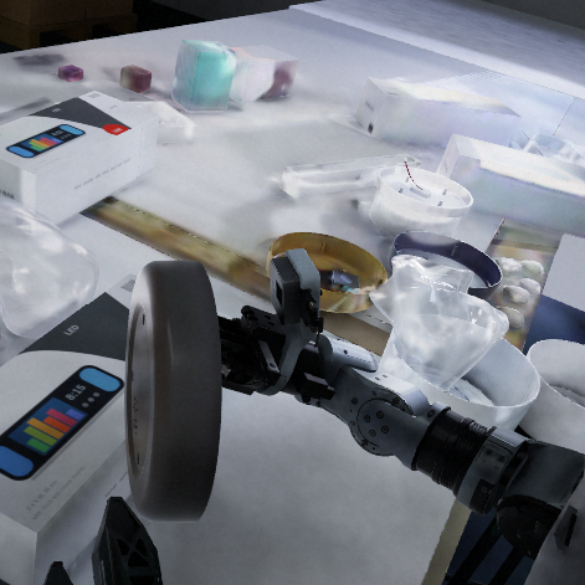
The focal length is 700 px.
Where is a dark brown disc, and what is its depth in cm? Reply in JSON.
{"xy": [175, 369], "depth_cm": 38.7}
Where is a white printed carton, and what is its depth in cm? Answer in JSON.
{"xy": [55, 167], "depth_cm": 97.5}
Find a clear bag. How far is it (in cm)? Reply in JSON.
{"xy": [37, 261], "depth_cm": 80.4}
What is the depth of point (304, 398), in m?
0.569
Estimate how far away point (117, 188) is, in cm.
114.8
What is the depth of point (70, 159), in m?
0.999
